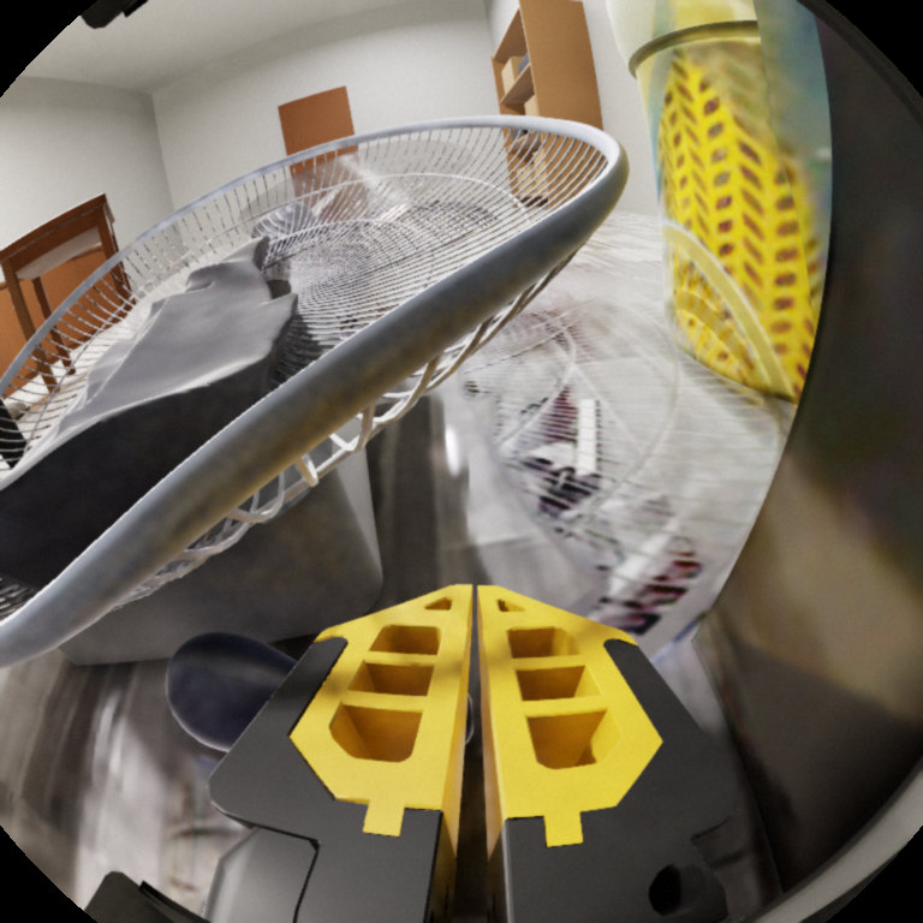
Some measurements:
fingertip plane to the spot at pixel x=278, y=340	7.5 centimeters.
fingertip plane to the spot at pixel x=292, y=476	3.1 centimeters.
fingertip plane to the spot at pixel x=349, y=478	4.9 centimeters.
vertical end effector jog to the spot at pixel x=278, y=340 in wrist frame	4.8 centimeters up.
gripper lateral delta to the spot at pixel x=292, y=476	5.4 centimeters to the left.
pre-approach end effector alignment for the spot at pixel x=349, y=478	4.2 centimeters to the left, then 0.4 centimeters up.
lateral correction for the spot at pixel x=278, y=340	Left.
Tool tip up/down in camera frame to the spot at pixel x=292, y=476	Up.
